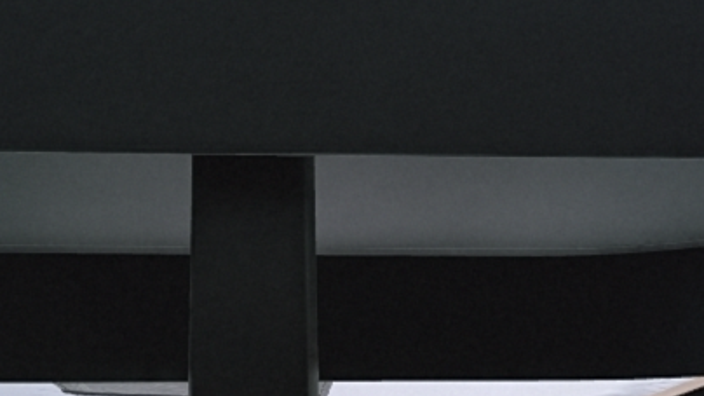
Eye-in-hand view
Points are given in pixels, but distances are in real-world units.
need distance the spot at (494,269) to the spot at (269,292)
The actual distance between the spot at (494,269) and the spot at (269,292) is close to 16.2 cm.
Range to the spot at (349,271)?
Looking through the camera, the spot at (349,271) is about 24.1 cm away.
The spot at (589,0): less than 5.2 cm from camera? Answer yes or no.
no
Guess how far the spot at (169,222) is from the lens.
Along the camera's viewing axis, the spot at (169,222) is 21.1 cm out.
depth of the spot at (23,236)
From where the picture was taken, the spot at (23,236) is about 21.8 cm away.
Kindly provide the distance between the spot at (589,0) and the spot at (349,271).
The distance from the spot at (589,0) to the spot at (349,271) is 15.2 cm.
What is the true 3D distance from the spot at (23,236) to the spot at (471,166)?
The distance separating the spot at (23,236) and the spot at (471,166) is roughly 9.5 cm.
camera to the spot at (269,292) longer than camera to the spot at (494,269)? Answer yes or no.
no
